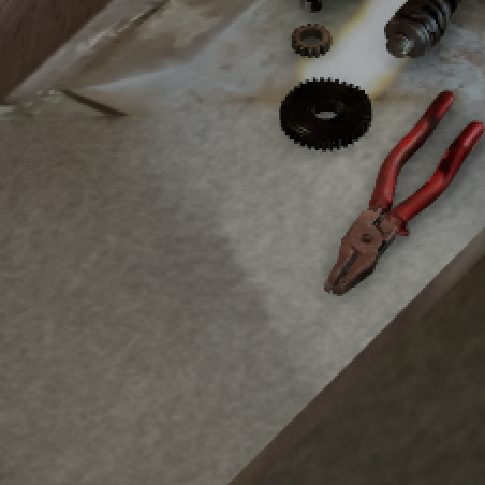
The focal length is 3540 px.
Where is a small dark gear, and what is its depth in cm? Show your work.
Position in the image: (322, 46)
Edges: (291, 40), (332, 40)
Size in the image = 332 - 291 = 41 px
Physical size ≈ 3.4 cm
Distance from the camera = focal length * physical size / size in the image = 3540 * 3.4 / 41 = 293.6 cm
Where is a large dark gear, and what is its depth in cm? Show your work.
Position in the image: (353, 123)
Edges: (278, 114), (371, 114)
Size in the image = 371 - 278 = 93 px
Physical size ≈ 7.5 cm
Distance from the camera = focal length * physical size / size in the image = 3540 * 7.5 / 93 = 285.5 cm
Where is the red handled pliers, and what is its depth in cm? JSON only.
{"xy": [368, 226], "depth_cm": 280.4}
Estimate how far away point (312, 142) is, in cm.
287.0
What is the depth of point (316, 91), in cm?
290.8
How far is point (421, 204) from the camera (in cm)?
282.1
